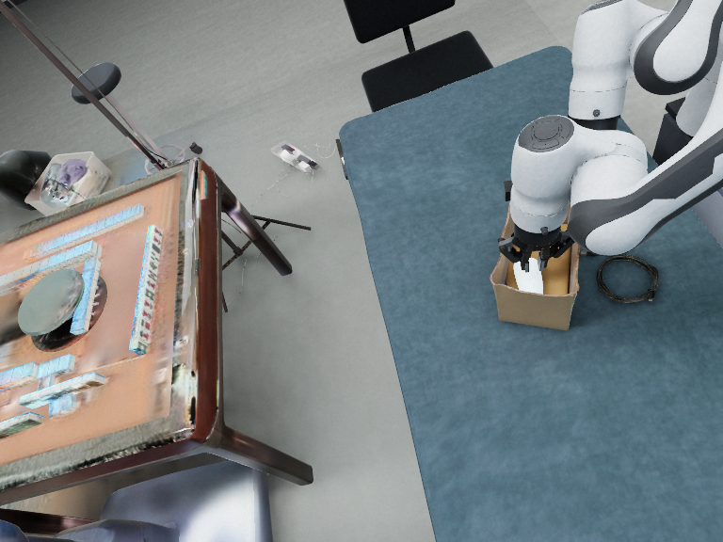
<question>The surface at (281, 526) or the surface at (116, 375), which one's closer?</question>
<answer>The surface at (116, 375).</answer>
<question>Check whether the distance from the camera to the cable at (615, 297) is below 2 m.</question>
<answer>Yes.</answer>
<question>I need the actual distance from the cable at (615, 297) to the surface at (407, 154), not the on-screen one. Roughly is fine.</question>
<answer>0.7 m.</answer>
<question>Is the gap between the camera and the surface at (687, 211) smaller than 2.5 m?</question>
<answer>Yes.</answer>
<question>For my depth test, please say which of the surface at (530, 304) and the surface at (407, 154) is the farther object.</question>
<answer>The surface at (407, 154).</answer>
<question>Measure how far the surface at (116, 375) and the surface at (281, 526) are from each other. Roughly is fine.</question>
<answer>0.8 m.</answer>
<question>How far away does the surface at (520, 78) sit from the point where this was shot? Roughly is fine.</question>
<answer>1.4 m.</answer>
